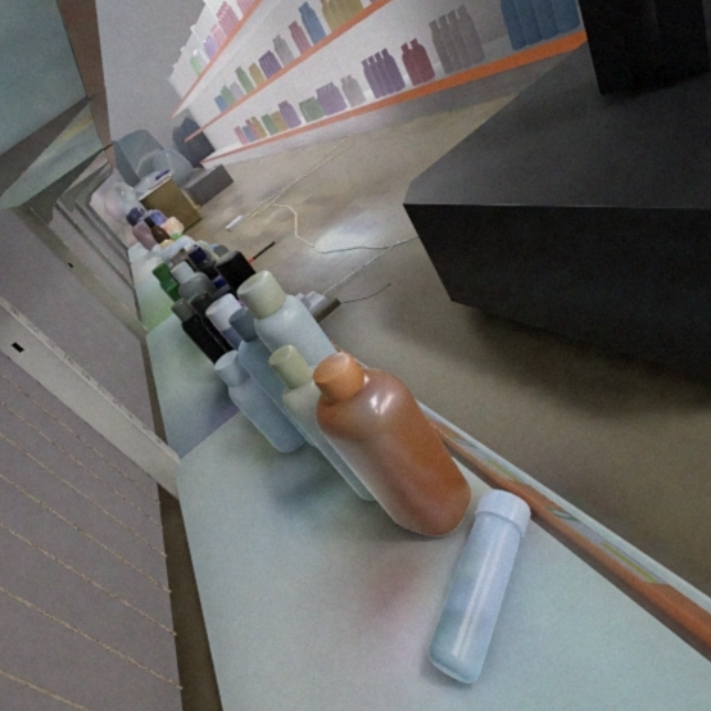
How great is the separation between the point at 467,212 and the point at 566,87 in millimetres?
331

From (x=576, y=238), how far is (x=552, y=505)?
289 mm

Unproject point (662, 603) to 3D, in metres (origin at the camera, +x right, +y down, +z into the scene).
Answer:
(0.209, 0.169, 0.328)

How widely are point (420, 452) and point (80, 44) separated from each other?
46.2 centimetres

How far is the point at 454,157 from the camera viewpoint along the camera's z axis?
83.0 centimetres

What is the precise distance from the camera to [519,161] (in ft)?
2.213

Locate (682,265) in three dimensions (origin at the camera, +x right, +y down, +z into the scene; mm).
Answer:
(302, -83, 455)

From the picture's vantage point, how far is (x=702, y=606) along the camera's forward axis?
35.4 cm

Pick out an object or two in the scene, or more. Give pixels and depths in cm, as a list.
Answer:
- amber bottle [397,457]: 39.8 cm
- white tube [463,626]: 35.3 cm

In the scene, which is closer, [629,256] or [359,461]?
[359,461]

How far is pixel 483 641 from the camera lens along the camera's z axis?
0.353m

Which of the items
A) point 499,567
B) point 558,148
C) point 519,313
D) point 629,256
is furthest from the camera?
point 519,313

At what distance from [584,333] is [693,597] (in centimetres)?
35.4

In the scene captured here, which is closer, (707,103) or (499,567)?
(499,567)

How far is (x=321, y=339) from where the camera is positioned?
521mm

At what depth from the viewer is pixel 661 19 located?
581 millimetres

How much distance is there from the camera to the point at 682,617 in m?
0.318

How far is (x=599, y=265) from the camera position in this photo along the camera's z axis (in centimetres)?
53.7
